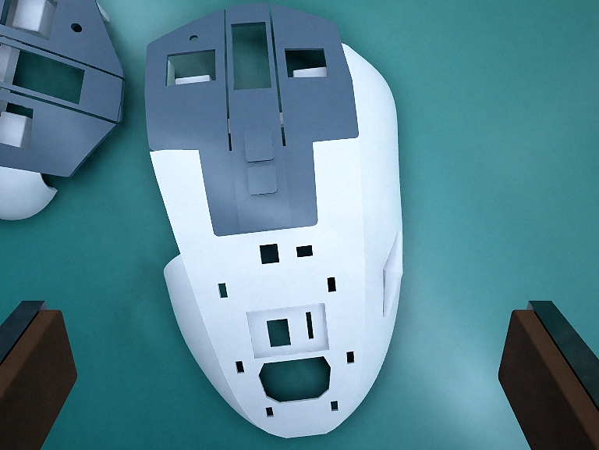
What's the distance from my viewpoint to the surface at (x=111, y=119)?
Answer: It's 5.6 inches away.
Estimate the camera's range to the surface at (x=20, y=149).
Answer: I'd say 5.3 inches.
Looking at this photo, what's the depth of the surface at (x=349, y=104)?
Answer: 5.1 inches from the camera.
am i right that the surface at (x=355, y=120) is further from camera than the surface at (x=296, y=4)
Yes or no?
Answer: no
